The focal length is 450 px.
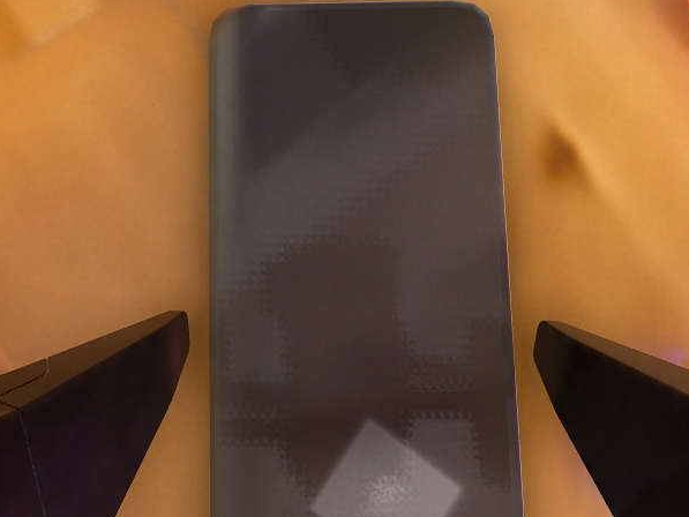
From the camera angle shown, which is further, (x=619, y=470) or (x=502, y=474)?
(x=502, y=474)

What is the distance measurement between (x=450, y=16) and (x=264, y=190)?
66mm

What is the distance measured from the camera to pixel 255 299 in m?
0.110

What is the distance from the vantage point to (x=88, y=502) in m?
0.072

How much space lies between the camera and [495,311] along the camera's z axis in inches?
4.37

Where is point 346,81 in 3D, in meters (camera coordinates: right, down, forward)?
(0.000, -0.045, 0.114)

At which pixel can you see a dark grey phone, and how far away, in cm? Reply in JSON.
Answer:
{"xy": [301, 434], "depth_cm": 10.8}

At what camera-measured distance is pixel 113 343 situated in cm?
8.2

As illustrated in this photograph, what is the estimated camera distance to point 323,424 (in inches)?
4.25

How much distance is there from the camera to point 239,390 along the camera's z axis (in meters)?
0.108

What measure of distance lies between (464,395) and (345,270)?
41 millimetres

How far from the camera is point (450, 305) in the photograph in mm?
111

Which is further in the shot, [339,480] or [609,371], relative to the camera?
[339,480]

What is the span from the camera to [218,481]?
107 millimetres

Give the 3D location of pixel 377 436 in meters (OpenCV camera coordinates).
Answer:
(0.008, 0.042, 0.108)

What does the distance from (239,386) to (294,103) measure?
7.2 centimetres

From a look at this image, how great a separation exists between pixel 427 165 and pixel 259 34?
2.17 inches

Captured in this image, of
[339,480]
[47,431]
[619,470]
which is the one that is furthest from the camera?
[339,480]
